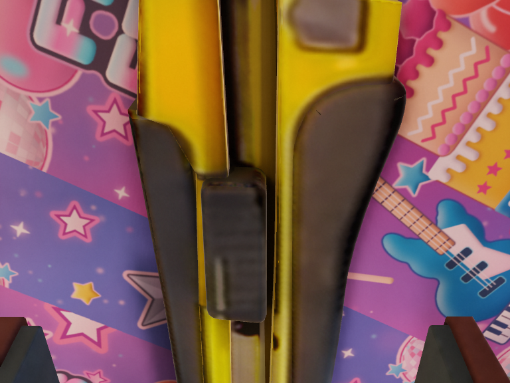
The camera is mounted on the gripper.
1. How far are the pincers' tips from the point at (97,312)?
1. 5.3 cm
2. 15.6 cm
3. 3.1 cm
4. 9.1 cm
1
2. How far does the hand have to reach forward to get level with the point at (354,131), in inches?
0.6 in
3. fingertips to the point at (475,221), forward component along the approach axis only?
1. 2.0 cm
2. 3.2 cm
2
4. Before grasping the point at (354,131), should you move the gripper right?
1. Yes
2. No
1
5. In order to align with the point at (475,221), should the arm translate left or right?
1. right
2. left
1
